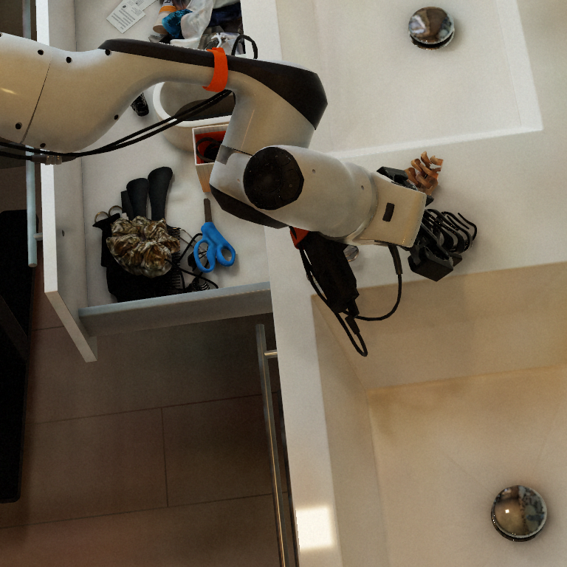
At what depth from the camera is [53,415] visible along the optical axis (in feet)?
8.937

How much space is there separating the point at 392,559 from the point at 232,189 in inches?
20.24

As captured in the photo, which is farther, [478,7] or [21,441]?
[21,441]

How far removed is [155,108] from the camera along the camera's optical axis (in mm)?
2167

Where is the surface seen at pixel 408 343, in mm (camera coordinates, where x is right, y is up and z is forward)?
(160, -77, 1819)

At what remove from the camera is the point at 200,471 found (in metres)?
2.643

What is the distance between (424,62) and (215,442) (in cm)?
91.9

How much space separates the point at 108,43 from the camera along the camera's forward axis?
1.543m

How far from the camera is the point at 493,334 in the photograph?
181.6 cm

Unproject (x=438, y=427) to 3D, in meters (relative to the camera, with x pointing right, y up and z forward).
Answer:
(0.199, -0.184, 1.821)

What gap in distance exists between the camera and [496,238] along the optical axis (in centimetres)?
179.4

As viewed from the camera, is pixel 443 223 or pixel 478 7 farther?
pixel 478 7

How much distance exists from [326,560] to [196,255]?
2.013 feet

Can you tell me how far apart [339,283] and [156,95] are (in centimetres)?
65.7

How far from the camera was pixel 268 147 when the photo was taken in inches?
59.69

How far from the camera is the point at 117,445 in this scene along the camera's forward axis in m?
2.683

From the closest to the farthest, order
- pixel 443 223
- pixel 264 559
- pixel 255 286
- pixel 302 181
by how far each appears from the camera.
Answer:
pixel 302 181
pixel 443 223
pixel 255 286
pixel 264 559
